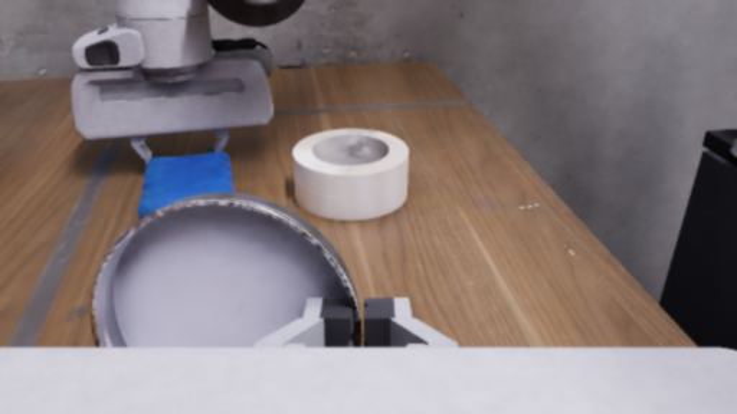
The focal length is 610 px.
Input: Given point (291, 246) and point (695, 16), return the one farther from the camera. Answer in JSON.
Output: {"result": "point (695, 16)"}
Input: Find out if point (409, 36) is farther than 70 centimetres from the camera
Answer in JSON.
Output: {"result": true}
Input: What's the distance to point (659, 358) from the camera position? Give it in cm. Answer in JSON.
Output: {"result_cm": 14.1}
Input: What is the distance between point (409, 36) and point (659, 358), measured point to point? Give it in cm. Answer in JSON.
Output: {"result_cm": 97.5}
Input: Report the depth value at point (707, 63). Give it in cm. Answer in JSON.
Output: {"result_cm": 116.5}
